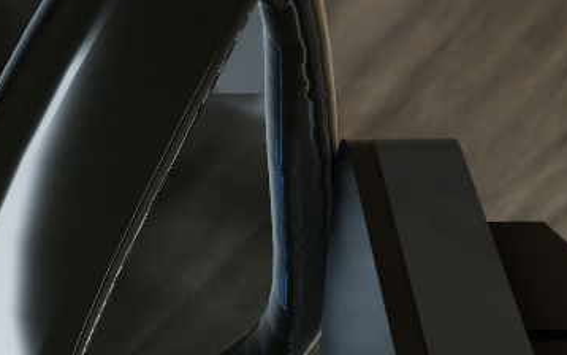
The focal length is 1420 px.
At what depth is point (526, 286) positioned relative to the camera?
8.0 cm

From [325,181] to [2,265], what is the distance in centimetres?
2.4

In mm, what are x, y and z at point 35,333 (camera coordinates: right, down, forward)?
(-13, 8, 76)

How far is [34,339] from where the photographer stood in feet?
0.249

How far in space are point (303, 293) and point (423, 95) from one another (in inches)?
1.59

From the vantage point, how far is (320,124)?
0.086 metres

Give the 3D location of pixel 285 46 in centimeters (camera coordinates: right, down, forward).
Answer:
(0.0, -0.7, 8.1)

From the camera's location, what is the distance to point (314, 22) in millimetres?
80

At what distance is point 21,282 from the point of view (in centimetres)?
7.4

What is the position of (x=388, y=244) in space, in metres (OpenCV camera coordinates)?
(0.006, 0.004, 0.076)

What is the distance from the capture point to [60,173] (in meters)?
0.072

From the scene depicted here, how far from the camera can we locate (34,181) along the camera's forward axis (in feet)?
0.237

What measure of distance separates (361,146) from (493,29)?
48 mm

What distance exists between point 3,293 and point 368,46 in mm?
62

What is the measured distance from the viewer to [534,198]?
0.143 m

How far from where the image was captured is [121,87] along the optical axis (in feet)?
0.234
